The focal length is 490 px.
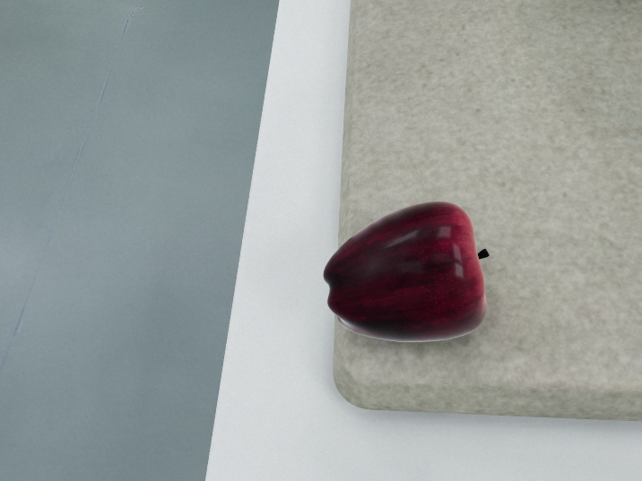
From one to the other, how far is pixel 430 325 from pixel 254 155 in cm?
119.1

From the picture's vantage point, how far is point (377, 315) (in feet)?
0.713

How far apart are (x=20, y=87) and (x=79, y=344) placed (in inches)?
40.47

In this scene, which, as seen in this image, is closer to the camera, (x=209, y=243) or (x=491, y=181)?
(x=491, y=181)

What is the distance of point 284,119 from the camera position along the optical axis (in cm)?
41.4

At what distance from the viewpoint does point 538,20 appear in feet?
1.136

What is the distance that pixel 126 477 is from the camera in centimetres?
99.3

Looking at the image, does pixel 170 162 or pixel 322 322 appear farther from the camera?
pixel 170 162

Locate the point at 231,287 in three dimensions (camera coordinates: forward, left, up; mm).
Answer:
(1162, 214, -114)

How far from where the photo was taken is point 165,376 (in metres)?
1.083

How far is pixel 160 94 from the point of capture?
1529 mm

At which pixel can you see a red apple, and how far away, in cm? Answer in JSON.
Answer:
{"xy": [383, 271], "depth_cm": 21.1}

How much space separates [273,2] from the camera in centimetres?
165.2

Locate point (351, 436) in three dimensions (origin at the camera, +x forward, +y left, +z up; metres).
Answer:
(0.285, -0.018, -0.116)

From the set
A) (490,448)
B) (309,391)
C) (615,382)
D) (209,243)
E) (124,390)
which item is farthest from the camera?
(209,243)

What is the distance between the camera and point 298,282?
0.339 metres

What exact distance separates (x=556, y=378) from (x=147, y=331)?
1.058 m

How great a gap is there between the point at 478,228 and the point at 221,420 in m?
0.195
